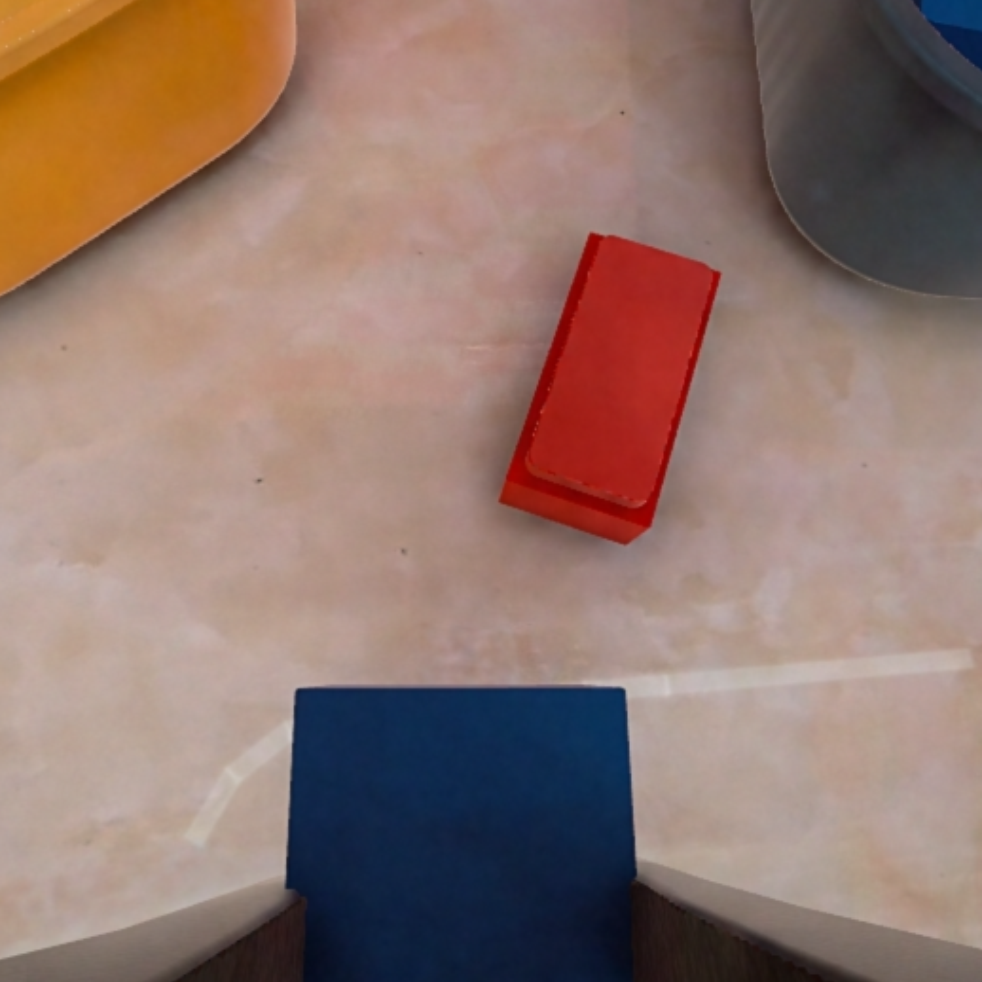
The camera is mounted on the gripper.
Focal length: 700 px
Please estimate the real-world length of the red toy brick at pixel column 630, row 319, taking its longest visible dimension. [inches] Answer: 2.6 inches.
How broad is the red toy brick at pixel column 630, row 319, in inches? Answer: 1.3 inches.
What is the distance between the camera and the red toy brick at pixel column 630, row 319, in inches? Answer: 6.0 inches.
